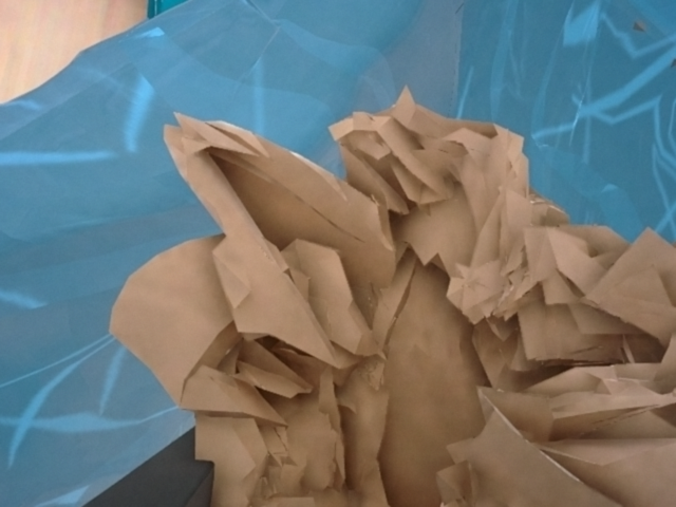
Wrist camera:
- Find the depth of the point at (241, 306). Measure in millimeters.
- ~83 millimeters.
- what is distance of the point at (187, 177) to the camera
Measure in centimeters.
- ~7.9 centimeters.
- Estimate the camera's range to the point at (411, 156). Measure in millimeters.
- ~88 millimeters.
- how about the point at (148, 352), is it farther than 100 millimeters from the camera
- No.
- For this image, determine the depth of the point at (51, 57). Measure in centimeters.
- ~37.1 centimeters.
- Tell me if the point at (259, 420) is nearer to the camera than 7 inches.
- Yes.
